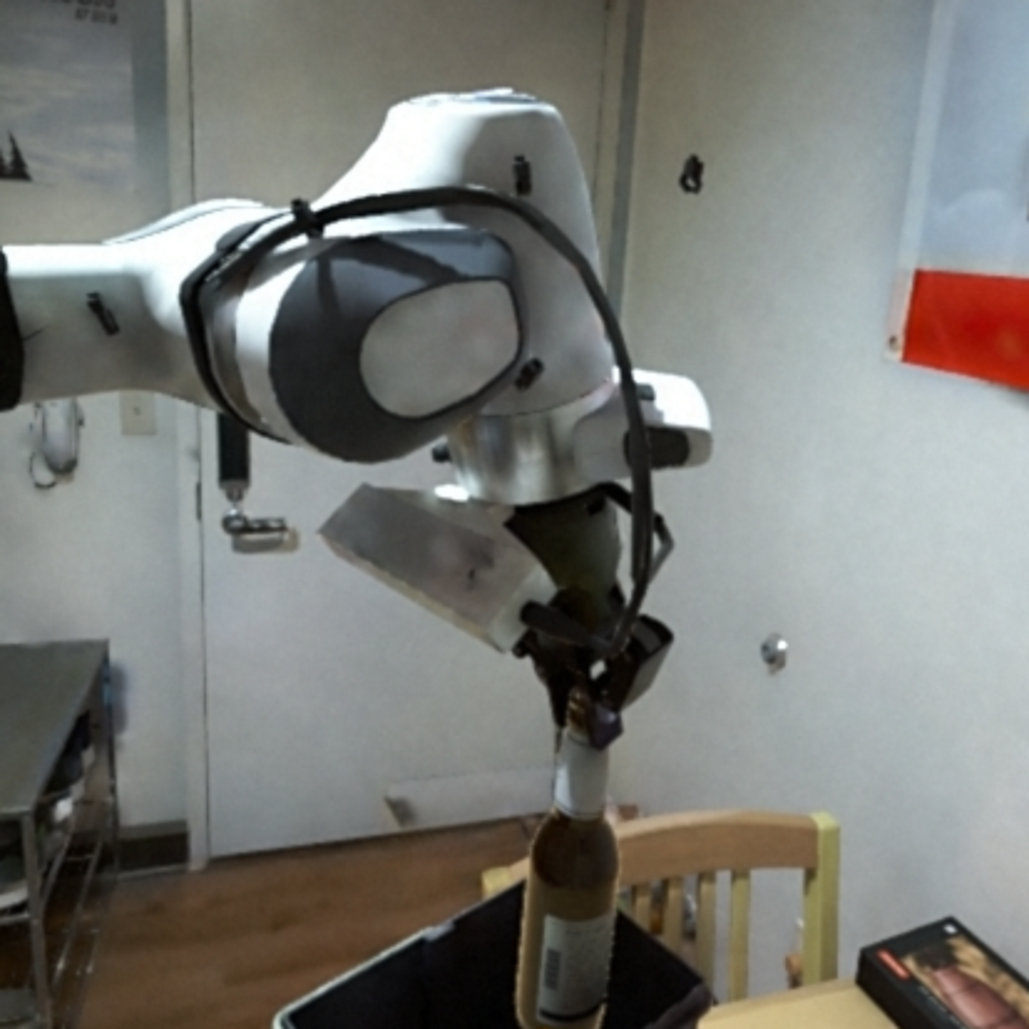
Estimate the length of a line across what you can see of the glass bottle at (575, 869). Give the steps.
True span ≈ 5.4 cm
Edge pixels: (529, 864), (618, 875)
Span in pixels = √((618 - 529)² + (875 - 864)²) = 90 px
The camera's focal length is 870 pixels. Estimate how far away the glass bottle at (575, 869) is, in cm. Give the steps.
Depth = focal length × true span / span in pixels = 870 × 5.4 / 90 = 52.2 cm
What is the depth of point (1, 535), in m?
1.95
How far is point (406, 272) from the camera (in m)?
0.31
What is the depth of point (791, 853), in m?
1.11
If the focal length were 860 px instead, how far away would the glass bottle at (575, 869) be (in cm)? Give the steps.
Depth = focal length × true span / span in pixels = 860 × 5.4 / 90 = 51.6 cm
